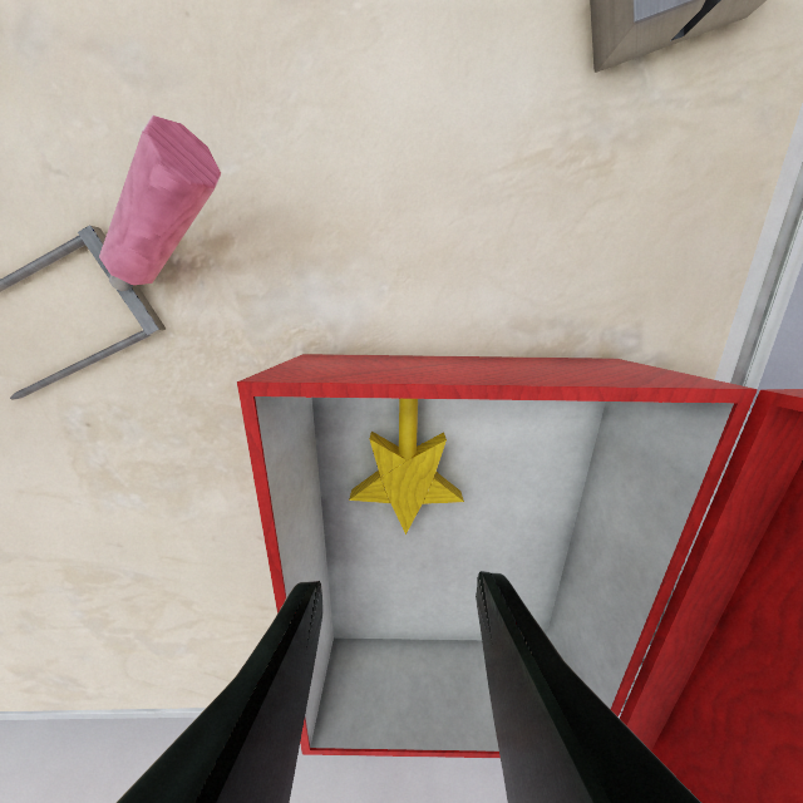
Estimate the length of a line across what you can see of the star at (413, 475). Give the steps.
Physical size ≈ 6.0 cm
Endpoints: (369, 437), (445, 503)
Size in the image = sqrt((445 - 369)^2 + (503 - 437)^2) = 101 px
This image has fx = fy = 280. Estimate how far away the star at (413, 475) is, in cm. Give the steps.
Depth = focal length * physical size / size in the image = 280 * 6.0 / 101 = 16.6 cm
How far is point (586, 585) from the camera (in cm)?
16.8
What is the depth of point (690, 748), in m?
0.136
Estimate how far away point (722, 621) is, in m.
0.122
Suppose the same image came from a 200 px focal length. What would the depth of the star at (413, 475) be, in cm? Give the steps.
Depth = focal length * physical size / size in the image = 200 * 6.0 / 101 = 11.9 cm
